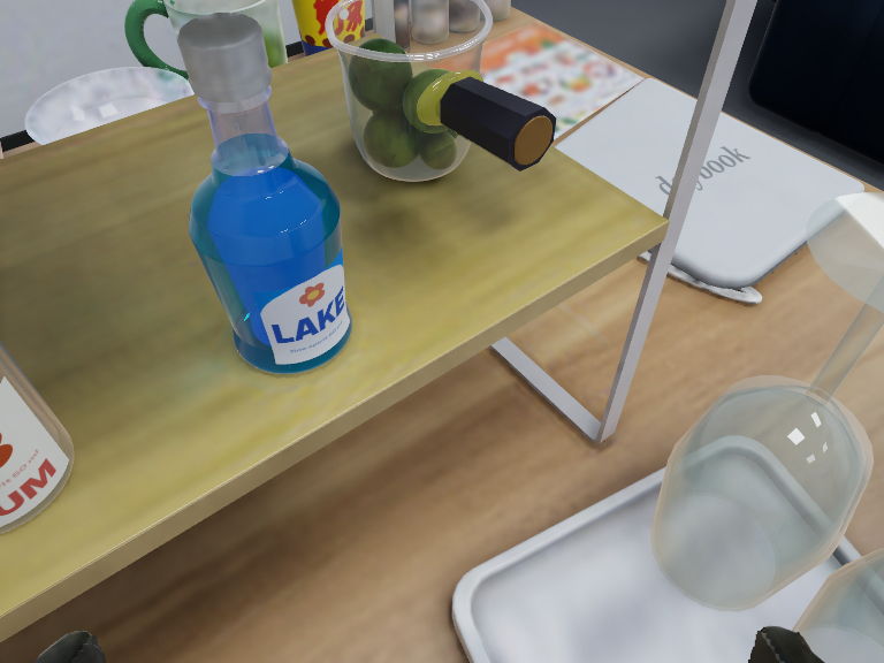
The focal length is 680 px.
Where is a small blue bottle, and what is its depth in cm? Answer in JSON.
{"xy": [273, 239], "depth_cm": 17.6}
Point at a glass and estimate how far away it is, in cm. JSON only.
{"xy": [800, 471], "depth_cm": 25.0}
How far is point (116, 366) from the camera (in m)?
0.220
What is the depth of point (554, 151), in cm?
30.1
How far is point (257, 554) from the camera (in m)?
0.354
